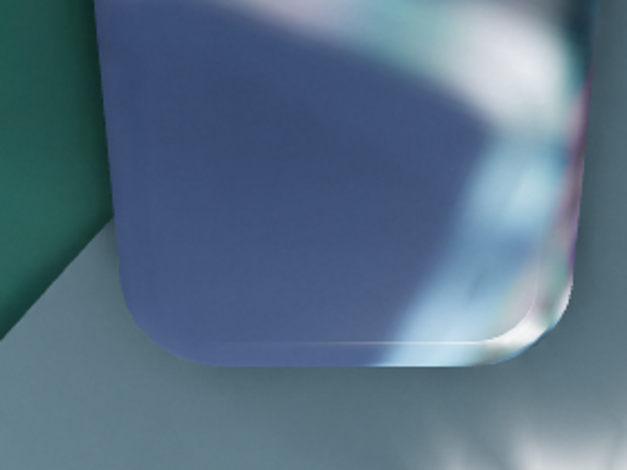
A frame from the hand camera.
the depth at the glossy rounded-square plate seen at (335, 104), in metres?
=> 0.092 metres
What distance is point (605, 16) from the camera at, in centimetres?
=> 9.1 centimetres
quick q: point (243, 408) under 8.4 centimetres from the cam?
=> no
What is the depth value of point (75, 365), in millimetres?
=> 108 millimetres
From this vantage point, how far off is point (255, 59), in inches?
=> 3.6 inches
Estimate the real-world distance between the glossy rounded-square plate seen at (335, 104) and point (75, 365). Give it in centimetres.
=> 3.5 centimetres
